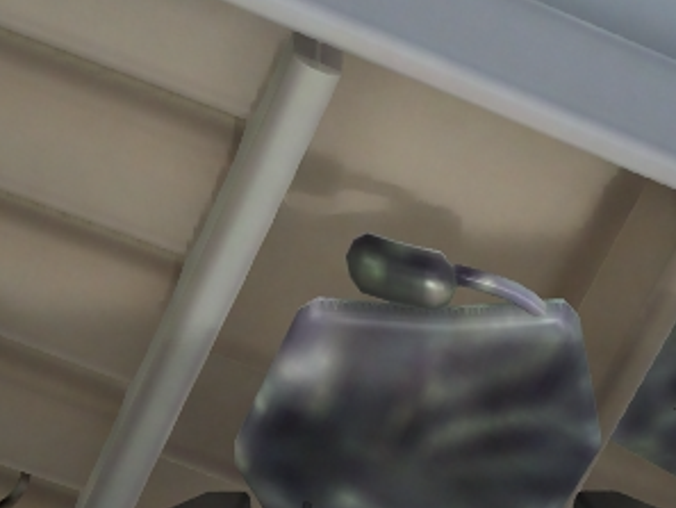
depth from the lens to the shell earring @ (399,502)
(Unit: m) 0.151 m
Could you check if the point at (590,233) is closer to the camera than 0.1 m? No
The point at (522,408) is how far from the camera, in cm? 14.5 cm
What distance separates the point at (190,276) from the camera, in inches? 6.3 in
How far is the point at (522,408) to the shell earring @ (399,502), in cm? 1.5 cm
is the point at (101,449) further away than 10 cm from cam Yes
